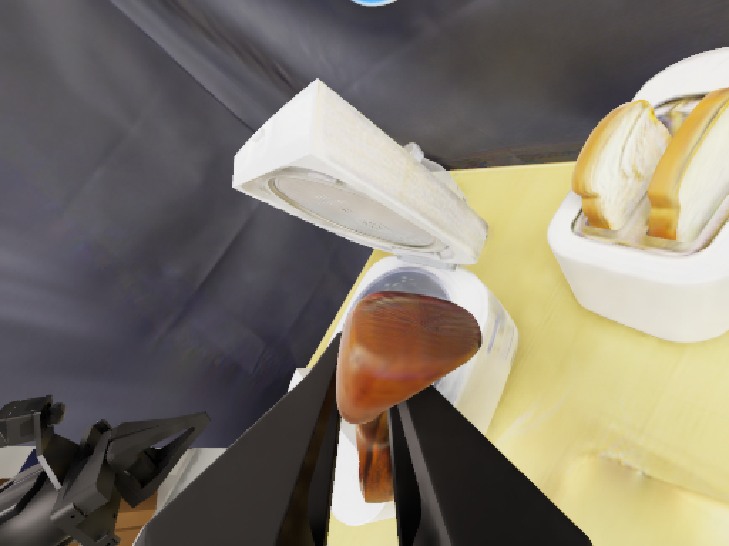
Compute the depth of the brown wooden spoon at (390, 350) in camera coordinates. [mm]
About 46 millimeters.
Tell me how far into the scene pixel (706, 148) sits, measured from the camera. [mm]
About 174 millimeters.
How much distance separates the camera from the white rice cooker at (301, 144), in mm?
About 145 millimeters.
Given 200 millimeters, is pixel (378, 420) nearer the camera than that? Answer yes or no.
Yes.
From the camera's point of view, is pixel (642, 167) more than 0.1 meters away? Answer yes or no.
Yes.
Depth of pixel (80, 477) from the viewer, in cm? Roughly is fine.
About 22 centimeters.
